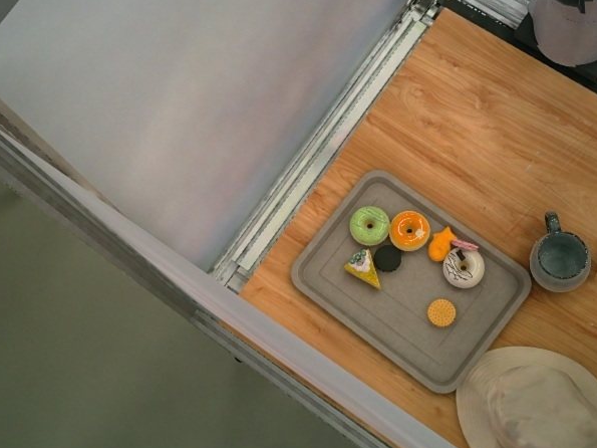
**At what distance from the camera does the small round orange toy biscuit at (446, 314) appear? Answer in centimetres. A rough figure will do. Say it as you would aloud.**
one hundred eighty-two centimetres

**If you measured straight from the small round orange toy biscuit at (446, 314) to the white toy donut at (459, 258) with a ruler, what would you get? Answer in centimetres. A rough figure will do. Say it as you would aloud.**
ten centimetres

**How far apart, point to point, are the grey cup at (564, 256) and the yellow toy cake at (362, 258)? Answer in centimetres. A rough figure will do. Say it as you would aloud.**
thirty-four centimetres

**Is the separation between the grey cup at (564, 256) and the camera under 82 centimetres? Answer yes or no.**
no

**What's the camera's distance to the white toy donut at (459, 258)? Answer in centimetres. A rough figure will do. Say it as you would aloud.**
one hundred eighty-two centimetres

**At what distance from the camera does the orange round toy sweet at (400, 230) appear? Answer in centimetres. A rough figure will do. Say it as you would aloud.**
one hundred eighty-five centimetres

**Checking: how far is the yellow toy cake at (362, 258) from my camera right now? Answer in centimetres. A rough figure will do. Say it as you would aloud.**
one hundred eighty-three centimetres

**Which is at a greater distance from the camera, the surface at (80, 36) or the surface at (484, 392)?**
the surface at (484, 392)

